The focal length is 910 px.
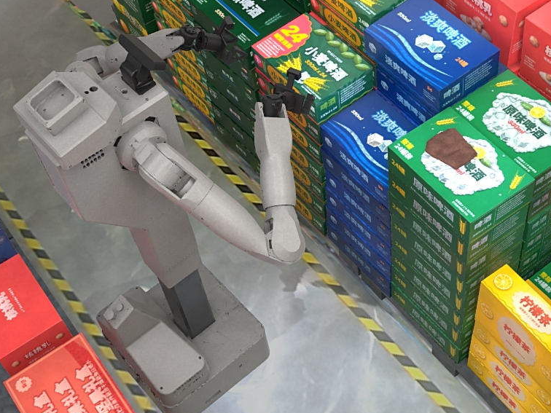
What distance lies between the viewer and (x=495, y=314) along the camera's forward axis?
3090mm

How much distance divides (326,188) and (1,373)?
1530 mm

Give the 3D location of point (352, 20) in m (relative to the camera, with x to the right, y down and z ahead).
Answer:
(0.282, -0.685, 3.340)

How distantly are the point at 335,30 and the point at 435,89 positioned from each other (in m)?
0.660

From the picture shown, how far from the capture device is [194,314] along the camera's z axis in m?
3.562

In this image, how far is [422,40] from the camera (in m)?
3.135

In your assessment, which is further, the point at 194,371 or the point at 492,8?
the point at 194,371

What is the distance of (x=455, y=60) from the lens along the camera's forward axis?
10.036 feet

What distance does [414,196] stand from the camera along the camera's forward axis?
3.050 meters

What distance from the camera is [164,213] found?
298.5 cm

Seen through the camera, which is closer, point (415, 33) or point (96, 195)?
point (96, 195)

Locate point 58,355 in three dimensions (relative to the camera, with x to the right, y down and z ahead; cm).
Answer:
(-73.3, 50.3, 312.9)

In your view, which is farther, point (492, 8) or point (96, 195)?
point (492, 8)

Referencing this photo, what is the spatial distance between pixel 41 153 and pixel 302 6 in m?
1.405

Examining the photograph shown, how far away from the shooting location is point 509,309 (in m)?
2.987

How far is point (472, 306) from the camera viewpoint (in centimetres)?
327.1

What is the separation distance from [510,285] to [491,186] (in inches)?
15.15
